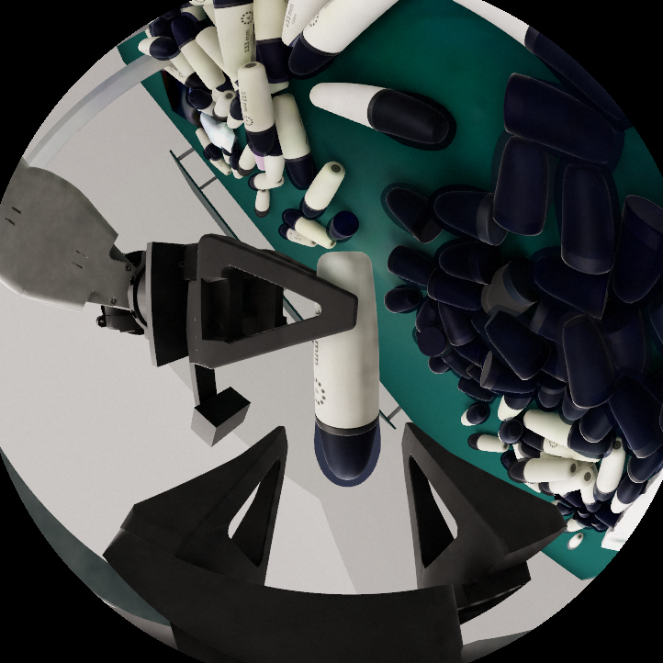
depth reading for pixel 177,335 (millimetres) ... 121
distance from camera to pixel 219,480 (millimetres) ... 55
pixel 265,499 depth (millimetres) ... 81
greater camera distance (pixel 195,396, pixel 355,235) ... pixel 355,235
